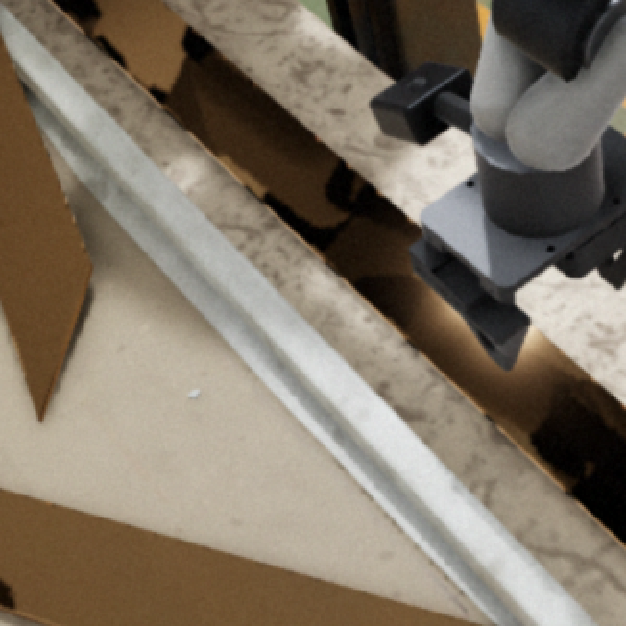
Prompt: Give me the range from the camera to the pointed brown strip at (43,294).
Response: ~36.4 in

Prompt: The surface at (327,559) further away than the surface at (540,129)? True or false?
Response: True

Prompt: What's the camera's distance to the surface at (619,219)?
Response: ~29.5 in

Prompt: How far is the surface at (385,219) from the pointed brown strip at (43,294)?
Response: ~8.8 in

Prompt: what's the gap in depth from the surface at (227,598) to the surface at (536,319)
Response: ~6.1 in

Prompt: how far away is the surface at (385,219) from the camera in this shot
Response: ~39.6 in

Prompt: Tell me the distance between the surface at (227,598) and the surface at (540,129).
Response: ~10.9 in

